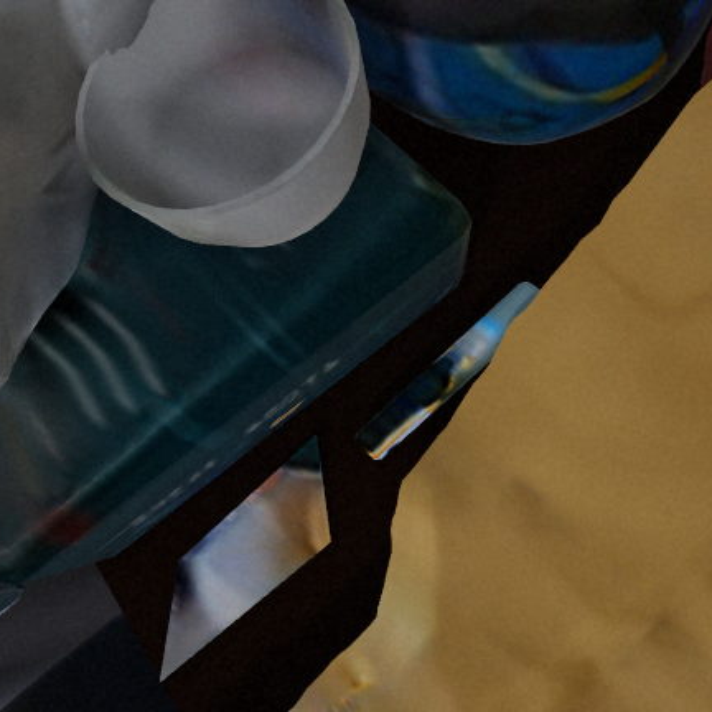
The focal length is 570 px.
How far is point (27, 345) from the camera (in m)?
0.254
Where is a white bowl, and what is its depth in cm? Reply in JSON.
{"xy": [218, 96], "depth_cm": 22.9}
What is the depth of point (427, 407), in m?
0.275
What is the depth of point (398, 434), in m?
0.275
